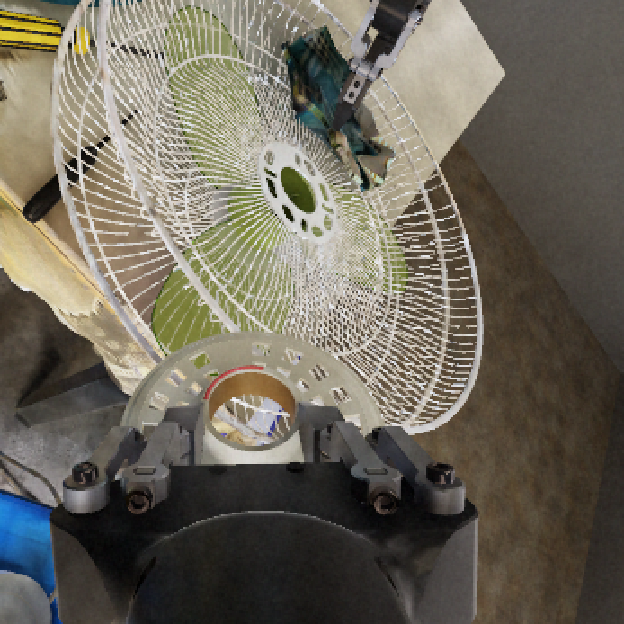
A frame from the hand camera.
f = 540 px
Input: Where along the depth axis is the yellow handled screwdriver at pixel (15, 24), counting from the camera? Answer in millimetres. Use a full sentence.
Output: The camera is separated from the yellow handled screwdriver at pixel (15, 24) by 378 millimetres.
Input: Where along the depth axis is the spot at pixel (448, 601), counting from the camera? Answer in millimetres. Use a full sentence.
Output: The camera is separated from the spot at pixel (448, 601) by 113 millimetres.
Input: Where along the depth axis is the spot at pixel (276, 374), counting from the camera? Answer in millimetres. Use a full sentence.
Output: The camera is separated from the spot at pixel (276, 374) by 231 millimetres.
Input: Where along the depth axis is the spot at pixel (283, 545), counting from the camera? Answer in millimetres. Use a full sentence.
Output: The camera is separated from the spot at pixel (283, 545) by 80 millimetres.
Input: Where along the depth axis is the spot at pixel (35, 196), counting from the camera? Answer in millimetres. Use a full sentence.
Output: The camera is separated from the spot at pixel (35, 196) by 365 millimetres.
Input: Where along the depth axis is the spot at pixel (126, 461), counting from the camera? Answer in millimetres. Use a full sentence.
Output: The camera is separated from the spot at pixel (126, 461) by 141 millimetres.
